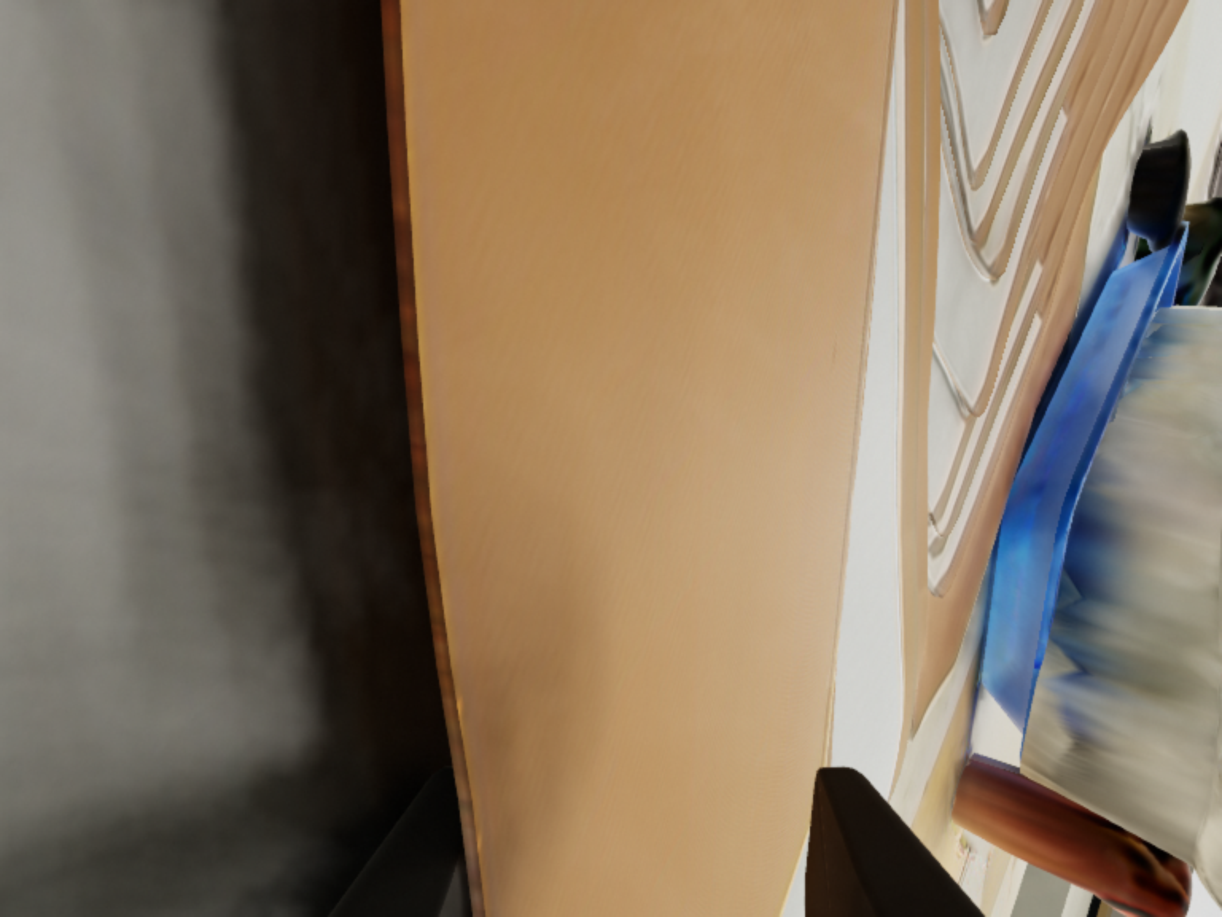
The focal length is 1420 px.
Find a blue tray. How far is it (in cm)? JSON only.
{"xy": [1141, 295], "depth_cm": 69.7}
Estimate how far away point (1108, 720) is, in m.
0.600
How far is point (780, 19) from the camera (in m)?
0.126
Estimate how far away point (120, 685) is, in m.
0.073
